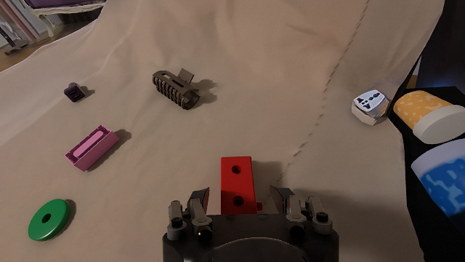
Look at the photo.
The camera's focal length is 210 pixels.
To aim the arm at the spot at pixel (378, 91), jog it 8.6 inches to the right and 4.6 inches up.
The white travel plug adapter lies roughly 9.7 inches from the fingertips.
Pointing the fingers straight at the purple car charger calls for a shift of 12.1 inches to the left and 4.9 inches up.
